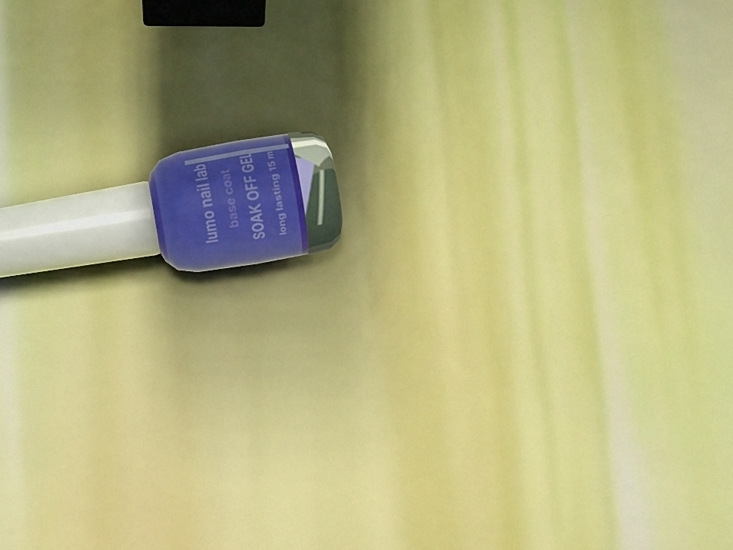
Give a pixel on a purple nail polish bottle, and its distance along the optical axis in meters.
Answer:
(291, 212), 0.543 meters

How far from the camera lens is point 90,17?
57.9cm

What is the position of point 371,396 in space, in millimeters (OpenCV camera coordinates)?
(1, 29, 562)

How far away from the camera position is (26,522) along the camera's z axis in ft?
1.81

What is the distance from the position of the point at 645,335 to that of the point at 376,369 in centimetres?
6.5

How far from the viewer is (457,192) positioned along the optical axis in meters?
0.57

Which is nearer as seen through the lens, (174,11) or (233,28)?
(174,11)

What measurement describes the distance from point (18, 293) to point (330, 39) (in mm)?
98

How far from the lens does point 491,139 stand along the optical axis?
0.58 metres

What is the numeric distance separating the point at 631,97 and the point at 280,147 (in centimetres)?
9.3

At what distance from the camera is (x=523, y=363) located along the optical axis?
0.57 meters

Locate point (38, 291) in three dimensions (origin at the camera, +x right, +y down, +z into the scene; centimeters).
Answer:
(-7.8, 0.4, 56.3)

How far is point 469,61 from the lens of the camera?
0.58 meters

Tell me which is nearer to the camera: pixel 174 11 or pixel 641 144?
pixel 174 11

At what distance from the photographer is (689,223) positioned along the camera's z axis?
576 millimetres

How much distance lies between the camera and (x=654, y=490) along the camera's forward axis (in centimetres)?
56.0

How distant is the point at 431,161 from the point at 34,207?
0.10 m
